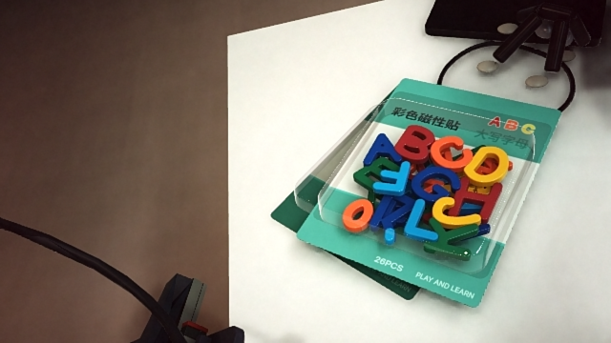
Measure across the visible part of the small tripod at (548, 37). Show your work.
Physical size ≈ 8.0 cm
Opposite edges: (497, 28), (587, 44)
Size in pixels = sqrt((587 - 497)^2 + (44 - 28)^2) = 91 px
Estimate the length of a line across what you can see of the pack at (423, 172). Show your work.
Physical size ≈ 12.7 cm
Opposite edges: (354, 142), (518, 213)
Size in pixels = sqrt((518 - 354)^2 + (213 - 142)^2) = 179 px
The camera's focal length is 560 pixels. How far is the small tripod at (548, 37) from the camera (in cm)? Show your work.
Distance from the camera = focal length * physical size / size in pixels = 560 * 8.0 / 91 = 49.2 cm
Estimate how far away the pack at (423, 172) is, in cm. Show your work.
Distance from the camera = focal length * physical size / size in pixels = 560 * 12.7 / 179 = 39.7 cm
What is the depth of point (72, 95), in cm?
196.2
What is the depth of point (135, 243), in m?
1.452
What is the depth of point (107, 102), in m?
1.894
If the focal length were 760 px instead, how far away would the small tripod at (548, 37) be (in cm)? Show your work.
Distance from the camera = focal length * physical size / size in pixels = 760 * 8.0 / 91 = 66.8 cm
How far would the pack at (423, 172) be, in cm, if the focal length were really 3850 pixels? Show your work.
Distance from the camera = focal length * physical size / size in pixels = 3850 * 12.7 / 179 = 273.2 cm
